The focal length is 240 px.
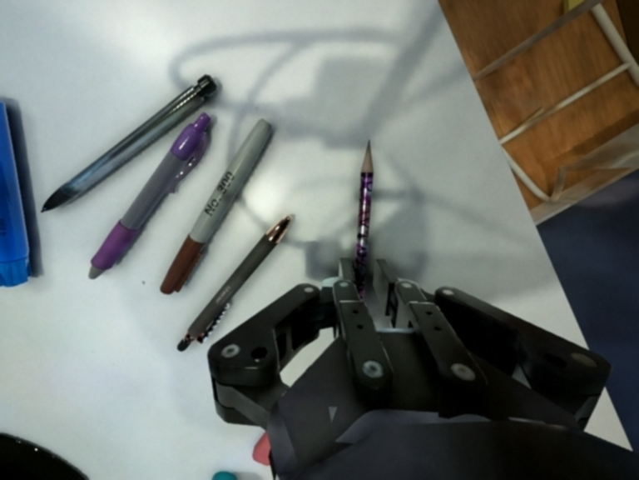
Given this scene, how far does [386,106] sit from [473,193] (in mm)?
78

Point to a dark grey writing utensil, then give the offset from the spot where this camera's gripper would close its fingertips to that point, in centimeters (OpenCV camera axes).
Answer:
(265, 242), offset (-6.5, -2.2, -1.6)

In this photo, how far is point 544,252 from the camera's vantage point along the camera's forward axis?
163mm

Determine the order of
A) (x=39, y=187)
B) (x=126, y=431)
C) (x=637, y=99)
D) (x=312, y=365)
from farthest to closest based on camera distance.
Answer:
(x=637, y=99) > (x=126, y=431) > (x=39, y=187) > (x=312, y=365)

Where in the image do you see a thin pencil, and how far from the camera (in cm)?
(364, 217), 15.1 cm

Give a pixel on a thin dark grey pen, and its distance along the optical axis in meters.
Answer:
[115, 155], 0.142 meters

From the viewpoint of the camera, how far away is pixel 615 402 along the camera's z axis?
0.386m

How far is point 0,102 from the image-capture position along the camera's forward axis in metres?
0.137

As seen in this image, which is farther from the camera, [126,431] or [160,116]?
[126,431]

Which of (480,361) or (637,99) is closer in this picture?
(480,361)

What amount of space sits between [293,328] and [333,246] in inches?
2.61

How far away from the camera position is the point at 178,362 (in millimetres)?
199

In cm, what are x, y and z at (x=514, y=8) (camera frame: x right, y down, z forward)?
(58.2, -68.9, 70.6)

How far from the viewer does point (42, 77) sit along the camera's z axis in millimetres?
139

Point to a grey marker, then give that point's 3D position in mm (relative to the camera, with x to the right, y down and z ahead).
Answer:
[181, 267], at (-93, 19, 160)

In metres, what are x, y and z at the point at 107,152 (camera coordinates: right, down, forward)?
(-0.127, -0.053, 0.142)

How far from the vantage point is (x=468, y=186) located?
0.151 m

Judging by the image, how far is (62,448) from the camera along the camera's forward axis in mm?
234

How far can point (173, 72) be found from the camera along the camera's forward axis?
5.38 inches

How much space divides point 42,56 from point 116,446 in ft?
1.058

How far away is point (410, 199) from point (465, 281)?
74mm
